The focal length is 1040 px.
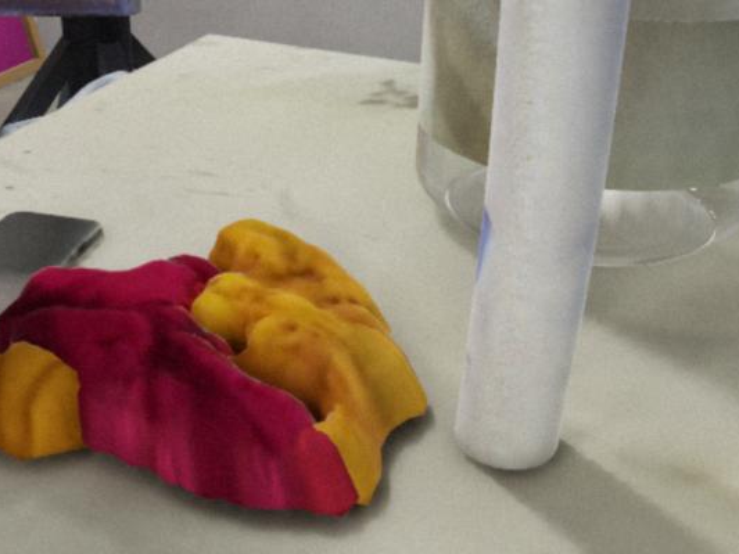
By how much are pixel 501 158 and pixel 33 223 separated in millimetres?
245

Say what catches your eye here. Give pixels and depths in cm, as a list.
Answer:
- yellow cloth (333, 330): 33.7 cm
- red cloth (182, 430): 29.7 cm

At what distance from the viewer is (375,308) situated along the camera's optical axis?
1.222ft

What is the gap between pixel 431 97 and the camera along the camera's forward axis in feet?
1.451

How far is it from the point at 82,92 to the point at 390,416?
16.99 inches

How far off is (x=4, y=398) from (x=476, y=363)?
0.141 metres

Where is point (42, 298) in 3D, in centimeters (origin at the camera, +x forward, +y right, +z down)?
(35.2, -11.2, 0.7)

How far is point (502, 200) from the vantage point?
278mm

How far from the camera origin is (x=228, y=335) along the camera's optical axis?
35.1cm

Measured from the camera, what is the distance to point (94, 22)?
1.640 metres

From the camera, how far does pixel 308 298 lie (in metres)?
0.356

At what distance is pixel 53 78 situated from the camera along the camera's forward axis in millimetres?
1672

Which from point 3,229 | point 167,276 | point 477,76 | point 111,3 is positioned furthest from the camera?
point 111,3

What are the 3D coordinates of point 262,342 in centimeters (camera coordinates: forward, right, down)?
(33.1, -3.4, 2.1)

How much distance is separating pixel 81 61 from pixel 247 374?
4.789 ft

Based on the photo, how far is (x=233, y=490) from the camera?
0.289m

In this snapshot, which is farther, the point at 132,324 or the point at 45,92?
the point at 45,92

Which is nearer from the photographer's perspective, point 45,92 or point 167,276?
point 167,276
